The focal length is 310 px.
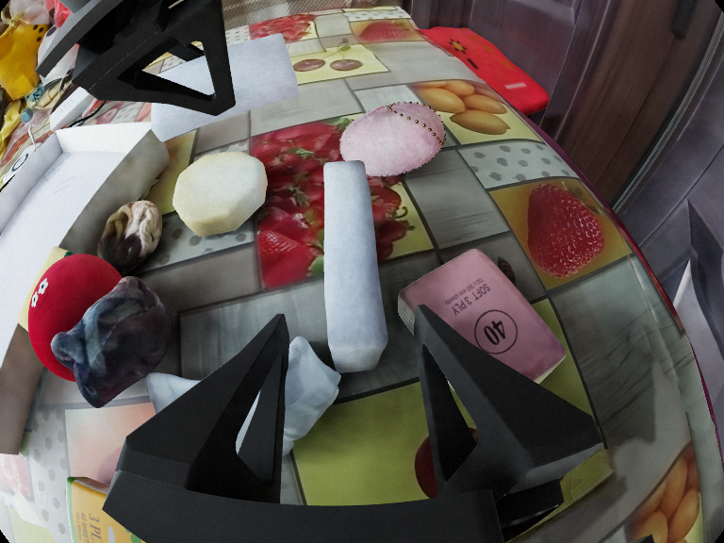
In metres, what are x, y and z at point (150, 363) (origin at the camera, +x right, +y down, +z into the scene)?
(-0.108, 0.047, 0.126)

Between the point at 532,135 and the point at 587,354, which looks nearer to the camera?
the point at 587,354

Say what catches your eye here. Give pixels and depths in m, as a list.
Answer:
- white block (357, 338): 0.101 m
- pink plush pendant (413, 145): 0.164 m
- crumpled white cloth (302, 386): 0.106 m

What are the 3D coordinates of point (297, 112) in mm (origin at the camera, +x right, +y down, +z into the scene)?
(-61, -149, 257)

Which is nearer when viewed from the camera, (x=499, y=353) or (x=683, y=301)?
(x=499, y=353)

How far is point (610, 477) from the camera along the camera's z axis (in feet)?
0.35

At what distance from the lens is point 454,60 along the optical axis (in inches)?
12.79

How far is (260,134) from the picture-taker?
243 millimetres

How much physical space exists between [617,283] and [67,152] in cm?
60.8

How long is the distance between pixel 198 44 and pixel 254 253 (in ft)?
1.56

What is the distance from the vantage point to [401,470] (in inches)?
4.74

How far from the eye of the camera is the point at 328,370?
0.446ft

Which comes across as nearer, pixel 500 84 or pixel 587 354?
pixel 587 354

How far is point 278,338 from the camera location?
0.10 metres

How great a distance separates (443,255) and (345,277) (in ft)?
0.28

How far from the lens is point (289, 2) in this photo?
0.46m

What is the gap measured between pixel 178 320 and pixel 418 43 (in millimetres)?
456

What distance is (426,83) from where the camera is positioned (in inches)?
11.01
